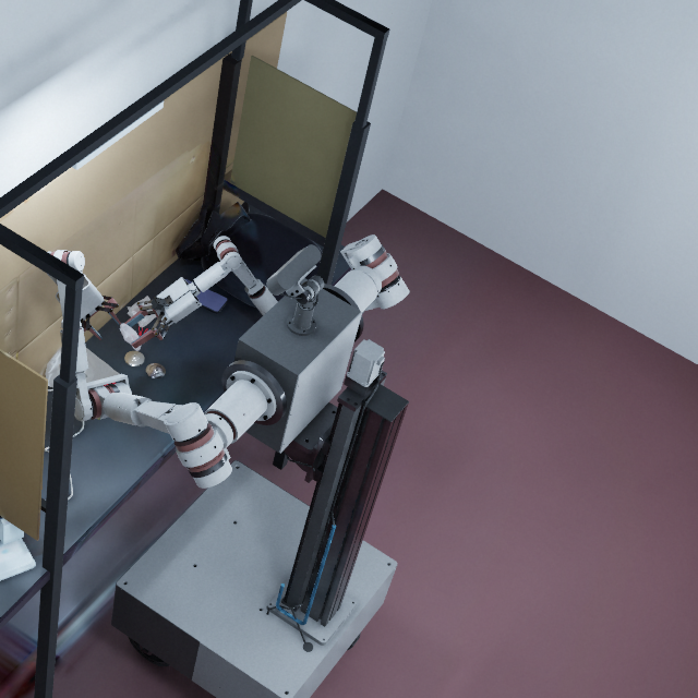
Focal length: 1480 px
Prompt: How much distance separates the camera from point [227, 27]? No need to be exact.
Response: 13 feet

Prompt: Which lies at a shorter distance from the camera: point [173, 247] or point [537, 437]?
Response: Point [173, 247]

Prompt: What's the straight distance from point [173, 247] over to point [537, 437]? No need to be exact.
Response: 5 feet

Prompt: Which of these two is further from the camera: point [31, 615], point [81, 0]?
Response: Point [31, 615]

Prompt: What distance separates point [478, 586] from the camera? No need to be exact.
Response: 15 feet

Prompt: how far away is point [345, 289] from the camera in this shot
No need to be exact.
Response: 12 feet

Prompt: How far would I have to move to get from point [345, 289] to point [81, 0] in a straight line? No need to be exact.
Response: 3 feet

